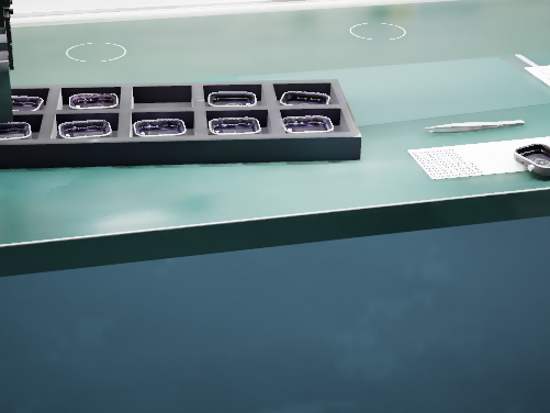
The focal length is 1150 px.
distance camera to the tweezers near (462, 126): 4.1 ft
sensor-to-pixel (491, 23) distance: 5.3 ft
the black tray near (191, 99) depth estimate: 4.2 ft
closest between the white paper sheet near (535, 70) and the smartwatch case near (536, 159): the smartwatch case
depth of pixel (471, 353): 7.2 ft
